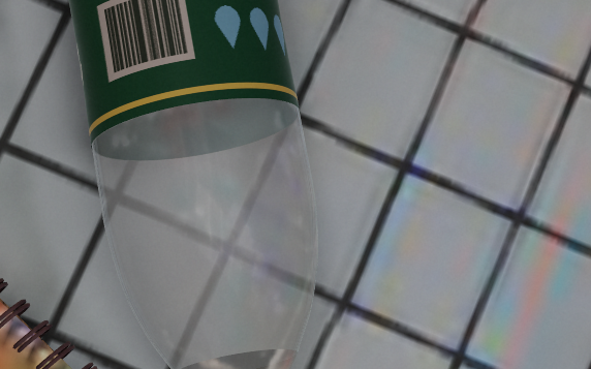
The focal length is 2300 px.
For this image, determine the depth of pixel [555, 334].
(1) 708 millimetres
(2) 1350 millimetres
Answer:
1
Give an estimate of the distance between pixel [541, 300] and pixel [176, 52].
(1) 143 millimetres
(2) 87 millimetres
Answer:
1
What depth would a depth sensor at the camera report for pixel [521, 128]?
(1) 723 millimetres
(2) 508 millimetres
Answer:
1
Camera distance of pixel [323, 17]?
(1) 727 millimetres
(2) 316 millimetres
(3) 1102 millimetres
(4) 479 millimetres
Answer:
1
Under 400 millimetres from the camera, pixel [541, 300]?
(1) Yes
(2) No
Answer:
2
